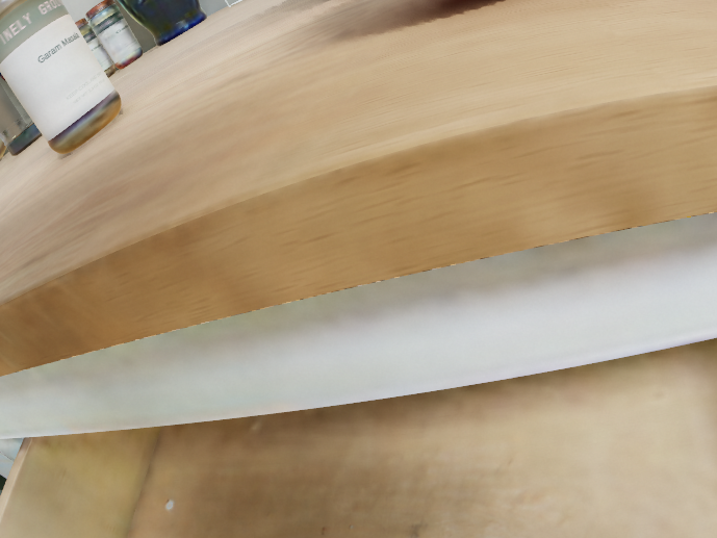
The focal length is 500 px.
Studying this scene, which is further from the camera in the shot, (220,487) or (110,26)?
(110,26)

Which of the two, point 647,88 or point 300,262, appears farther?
point 300,262

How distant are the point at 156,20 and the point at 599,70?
2.237ft

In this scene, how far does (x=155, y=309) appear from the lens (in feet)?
0.339

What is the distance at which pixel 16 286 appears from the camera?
0.372 feet

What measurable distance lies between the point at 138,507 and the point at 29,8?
1.022 ft

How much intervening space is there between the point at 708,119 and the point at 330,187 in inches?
2.33

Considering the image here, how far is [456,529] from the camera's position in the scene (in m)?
0.212

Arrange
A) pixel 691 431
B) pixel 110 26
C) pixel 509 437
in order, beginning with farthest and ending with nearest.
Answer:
pixel 110 26
pixel 509 437
pixel 691 431

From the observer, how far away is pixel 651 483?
18.7cm

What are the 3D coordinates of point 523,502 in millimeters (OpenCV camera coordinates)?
(77, 110, 209)

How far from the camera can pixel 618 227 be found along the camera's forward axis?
75mm

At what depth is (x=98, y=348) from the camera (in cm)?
11.7

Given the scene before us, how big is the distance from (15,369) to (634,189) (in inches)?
6.78

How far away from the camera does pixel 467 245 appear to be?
82mm

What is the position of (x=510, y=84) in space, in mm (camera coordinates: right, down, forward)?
(24, -31, 75)

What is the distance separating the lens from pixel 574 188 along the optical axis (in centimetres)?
7.2
